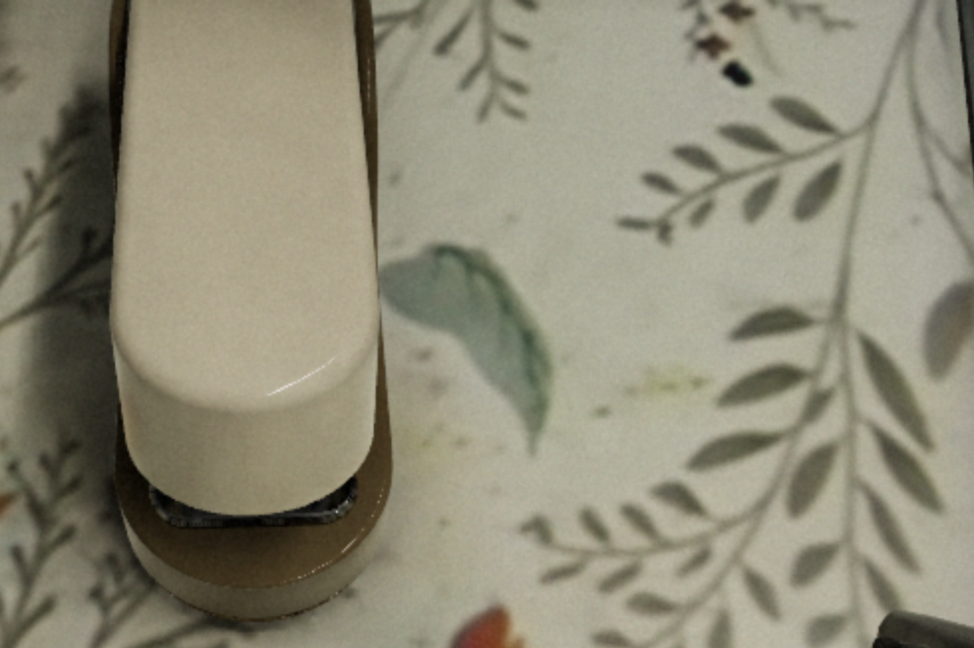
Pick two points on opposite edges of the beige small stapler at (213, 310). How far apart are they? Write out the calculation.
True size ≈ 2.1 cm
Edges: (109, 313), (379, 306)
Size in the image = √((379 − 109)² + (313 − 306)²) = 270 px
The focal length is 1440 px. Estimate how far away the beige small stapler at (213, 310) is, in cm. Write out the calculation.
Depth = focal length × true size / size in the image = 1440 × 2.1 / 270 = 11.2 cm
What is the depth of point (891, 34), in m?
0.180
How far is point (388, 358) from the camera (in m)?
0.158
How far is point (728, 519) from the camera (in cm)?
14.9
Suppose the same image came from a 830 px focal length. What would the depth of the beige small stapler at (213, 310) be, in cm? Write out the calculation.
Depth = focal length × true size / size in the image = 830 × 2.1 / 270 = 6.5 cm
